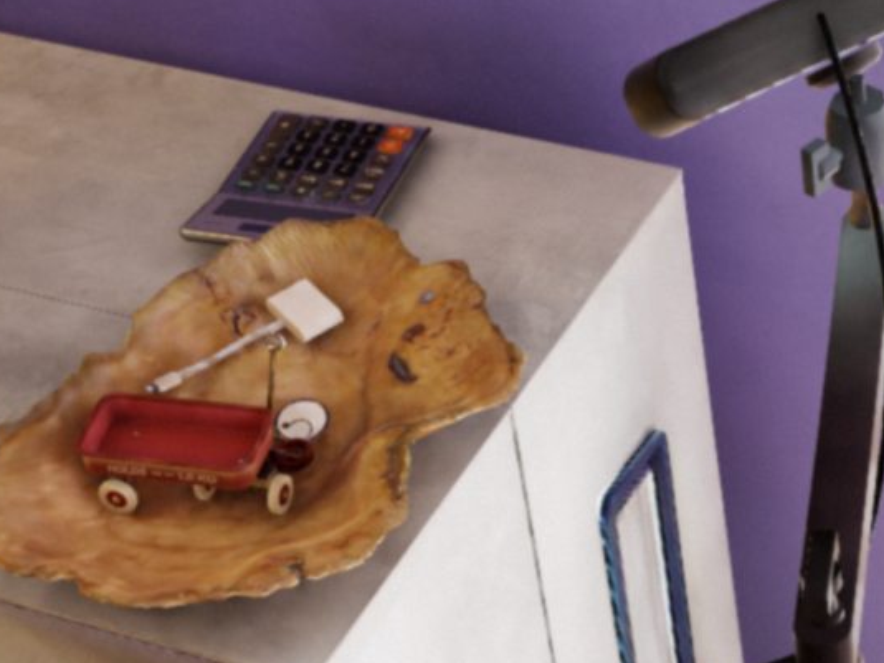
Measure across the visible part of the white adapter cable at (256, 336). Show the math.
Real size ≈ 11.0 cm
Endpoints: (158, 391), (326, 298)
Apparent size = √((326 - 158)² + (391 - 298)²) = 192 px
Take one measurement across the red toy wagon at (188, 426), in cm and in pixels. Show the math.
Real size ≈ 10.4 cm
Endpoints: (81, 432), (274, 423)
Apparent size = √((274 - 81)² + (432 - 423)²) = 193 px
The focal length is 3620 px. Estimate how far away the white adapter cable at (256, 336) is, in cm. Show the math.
Distance from the camera = focal length × real size / apparent size = 3620 × 11.0 / 192 = 207.4 cm
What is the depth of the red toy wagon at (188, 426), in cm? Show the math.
Distance from the camera = focal length × real size / apparent size = 3620 × 10.4 / 193 = 195.1 cm
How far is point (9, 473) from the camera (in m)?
1.902
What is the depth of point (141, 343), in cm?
197.4
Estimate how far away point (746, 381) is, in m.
2.241
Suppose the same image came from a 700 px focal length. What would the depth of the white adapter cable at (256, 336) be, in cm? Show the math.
Distance from the camera = focal length × real size / apparent size = 700 × 11.0 / 192 = 40.1 cm
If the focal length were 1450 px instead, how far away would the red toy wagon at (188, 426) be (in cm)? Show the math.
Distance from the camera = focal length × real size / apparent size = 1450 × 10.4 / 193 = 78.1 cm
